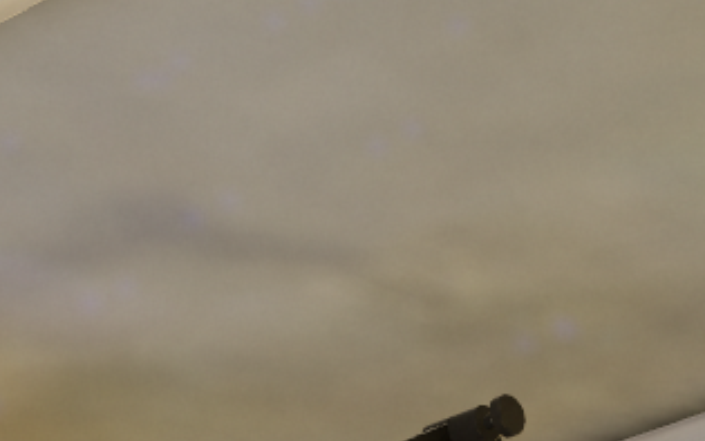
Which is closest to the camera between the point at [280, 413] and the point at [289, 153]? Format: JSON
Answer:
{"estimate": "point at [289, 153]"}
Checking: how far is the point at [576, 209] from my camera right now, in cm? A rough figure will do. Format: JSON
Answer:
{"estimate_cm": 222}
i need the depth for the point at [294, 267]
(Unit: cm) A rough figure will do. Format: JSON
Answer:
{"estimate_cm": 229}
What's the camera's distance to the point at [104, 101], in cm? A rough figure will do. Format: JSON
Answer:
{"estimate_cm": 203}
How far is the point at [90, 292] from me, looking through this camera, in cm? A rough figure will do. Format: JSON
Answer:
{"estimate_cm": 231}
